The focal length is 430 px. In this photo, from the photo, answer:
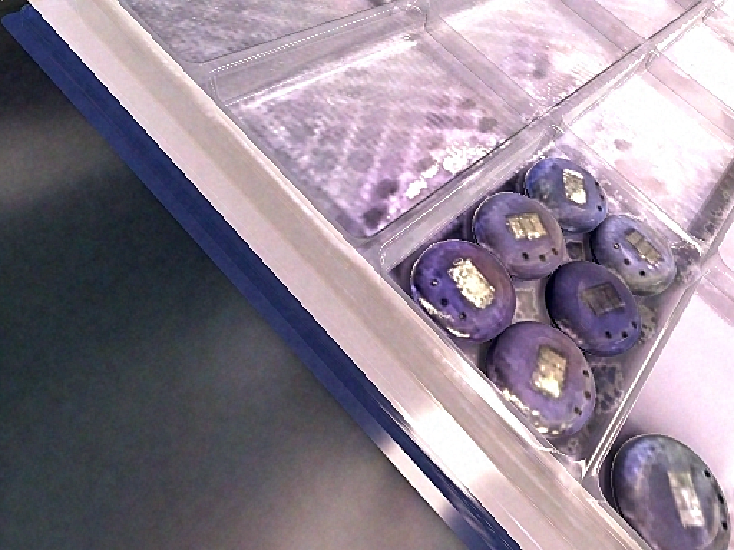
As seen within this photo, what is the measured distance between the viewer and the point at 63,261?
0.357 feet

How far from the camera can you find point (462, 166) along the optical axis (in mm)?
140

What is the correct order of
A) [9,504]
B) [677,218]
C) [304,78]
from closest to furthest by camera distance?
[9,504], [304,78], [677,218]

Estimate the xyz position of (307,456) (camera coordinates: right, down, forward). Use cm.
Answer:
(-1.4, 4.3, 10.4)

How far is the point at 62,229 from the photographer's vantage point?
4.42 inches

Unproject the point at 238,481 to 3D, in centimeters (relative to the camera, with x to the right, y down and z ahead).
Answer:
(-2.9, 4.6, 9.7)

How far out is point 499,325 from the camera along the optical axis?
0.352ft

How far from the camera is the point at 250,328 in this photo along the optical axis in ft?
0.37

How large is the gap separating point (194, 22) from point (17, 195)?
73 mm

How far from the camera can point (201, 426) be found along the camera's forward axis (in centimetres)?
10.0

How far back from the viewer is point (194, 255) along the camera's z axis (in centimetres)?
11.9

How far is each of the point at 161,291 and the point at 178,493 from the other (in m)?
0.05

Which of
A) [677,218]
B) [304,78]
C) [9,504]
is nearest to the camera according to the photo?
[9,504]

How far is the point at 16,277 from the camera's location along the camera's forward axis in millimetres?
104

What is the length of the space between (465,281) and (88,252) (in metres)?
0.10

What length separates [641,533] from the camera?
0.09 meters

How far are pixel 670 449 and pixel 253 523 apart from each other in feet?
0.32

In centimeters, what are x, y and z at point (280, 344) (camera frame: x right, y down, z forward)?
(-2.3, 1.8, 11.4)

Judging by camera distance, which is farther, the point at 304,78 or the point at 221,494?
the point at 304,78

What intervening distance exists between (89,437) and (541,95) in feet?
0.61

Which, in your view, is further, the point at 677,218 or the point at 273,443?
the point at 677,218

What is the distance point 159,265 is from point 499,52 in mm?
155

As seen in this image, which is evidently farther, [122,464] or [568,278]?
[568,278]
